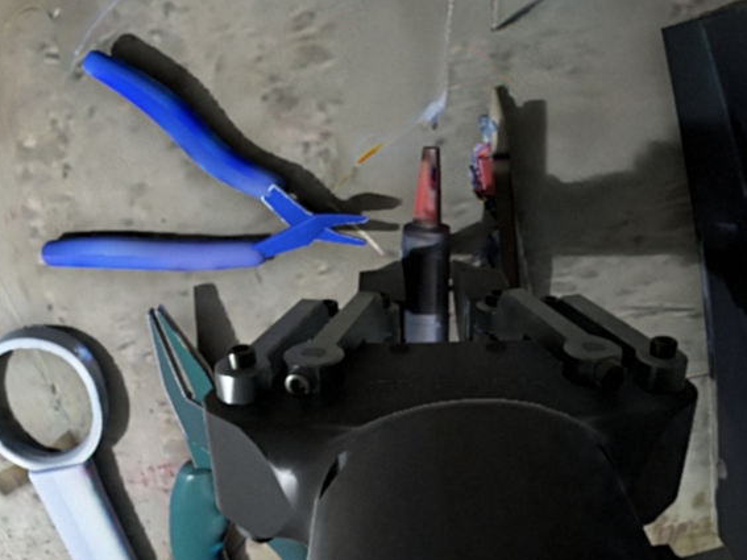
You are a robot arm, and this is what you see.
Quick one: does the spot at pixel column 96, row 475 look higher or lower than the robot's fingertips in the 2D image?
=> The spot at pixel column 96, row 475 is lower in the 2D image.
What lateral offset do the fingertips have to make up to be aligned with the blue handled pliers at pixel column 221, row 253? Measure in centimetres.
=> Looks like 7.1 cm to the left.
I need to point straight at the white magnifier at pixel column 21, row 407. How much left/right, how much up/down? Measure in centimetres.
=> 16.3 cm to the left and 6.2 cm down, then it's aligned.
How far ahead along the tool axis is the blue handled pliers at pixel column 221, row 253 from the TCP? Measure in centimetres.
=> Approx. 0.8 cm.
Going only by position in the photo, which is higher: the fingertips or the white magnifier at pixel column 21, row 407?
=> The fingertips are higher in the photo.
